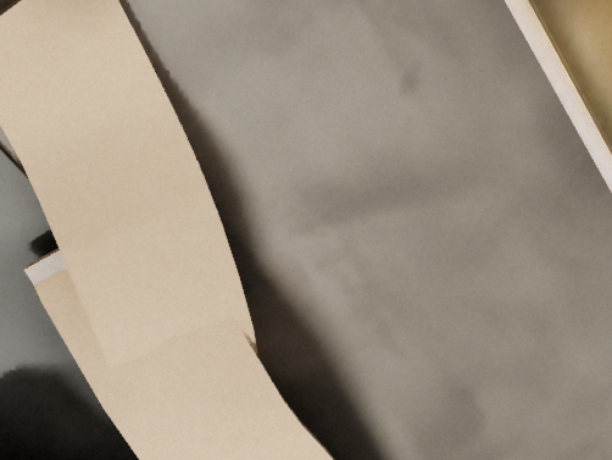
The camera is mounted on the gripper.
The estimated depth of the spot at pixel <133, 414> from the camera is 0.206m.
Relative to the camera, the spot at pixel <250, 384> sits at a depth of 0.207m.
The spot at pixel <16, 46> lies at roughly 0.176m from the camera.
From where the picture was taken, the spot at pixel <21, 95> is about 0.182m away.
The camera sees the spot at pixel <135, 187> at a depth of 0.191m.
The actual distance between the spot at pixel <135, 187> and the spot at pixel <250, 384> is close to 0.038m.
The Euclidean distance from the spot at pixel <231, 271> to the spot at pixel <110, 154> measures 0.025m.
